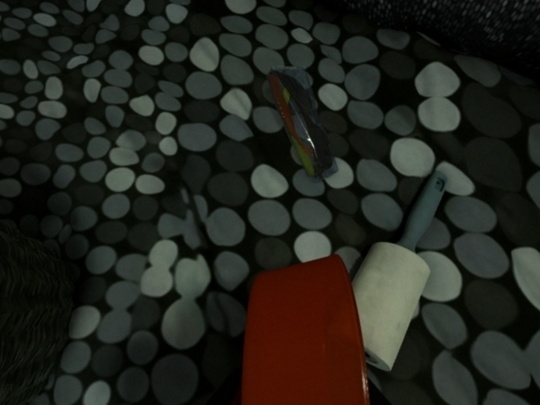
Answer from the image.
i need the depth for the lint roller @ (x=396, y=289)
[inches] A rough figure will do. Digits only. 10
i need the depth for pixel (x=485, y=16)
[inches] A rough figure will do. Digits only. 14
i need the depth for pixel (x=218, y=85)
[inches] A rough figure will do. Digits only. 16
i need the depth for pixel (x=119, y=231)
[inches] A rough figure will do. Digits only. 12
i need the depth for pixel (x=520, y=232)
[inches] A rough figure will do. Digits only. 12
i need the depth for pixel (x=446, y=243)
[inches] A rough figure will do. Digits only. 12
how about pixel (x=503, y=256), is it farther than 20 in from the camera no
